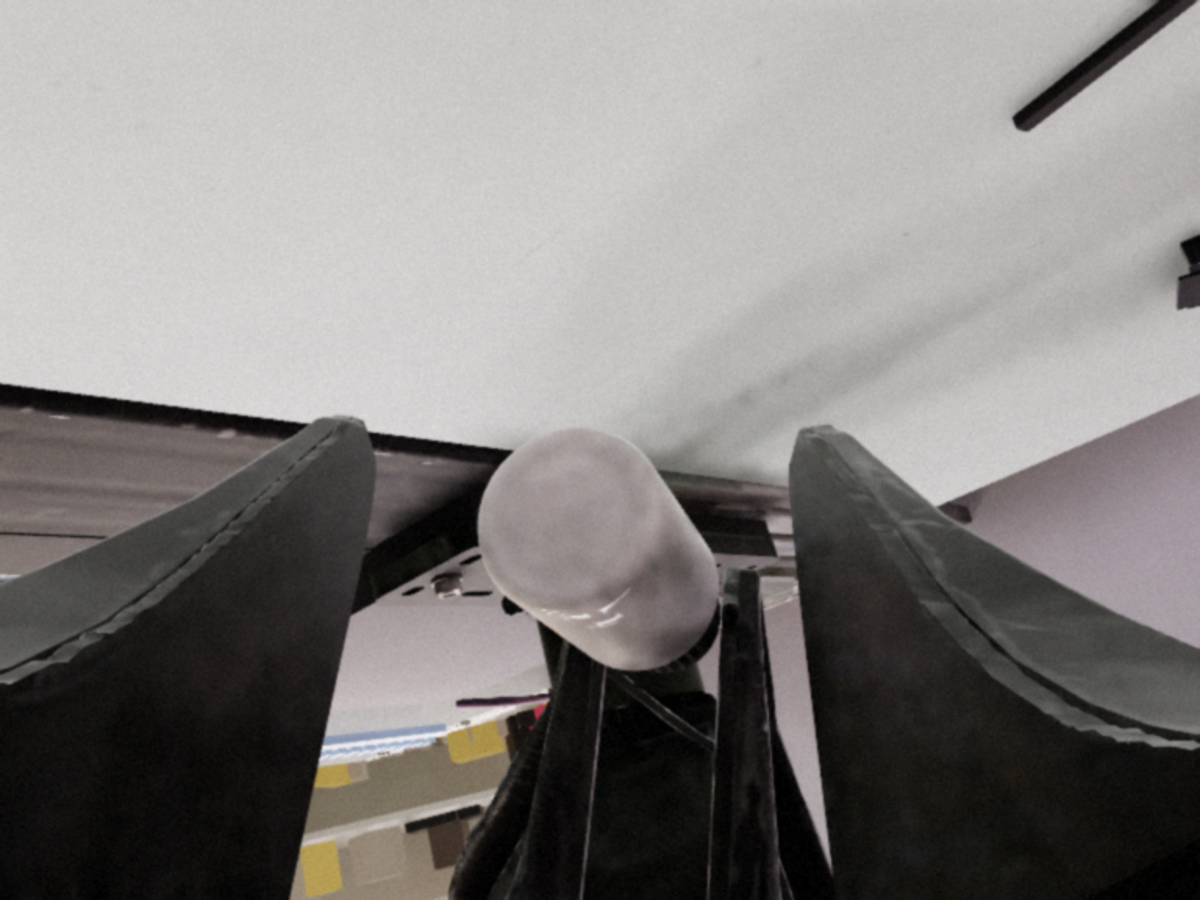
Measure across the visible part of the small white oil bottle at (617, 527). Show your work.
True size ≈ 1.9 cm
Edges: (547, 626), (657, 472)
Size in pixels = sqrt((657 - 547)^2 + (626 - 472)^2) = 189 px
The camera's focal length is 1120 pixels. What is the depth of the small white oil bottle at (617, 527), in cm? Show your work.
Depth = focal length * true size / size in pixels = 1120 * 1.9 / 189 = 11.3 cm
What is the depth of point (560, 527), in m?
0.11
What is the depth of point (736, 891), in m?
0.14
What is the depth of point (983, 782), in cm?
7.4
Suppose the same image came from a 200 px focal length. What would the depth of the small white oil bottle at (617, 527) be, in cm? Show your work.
Depth = focal length * true size / size in pixels = 200 * 1.9 / 189 = 2.0 cm
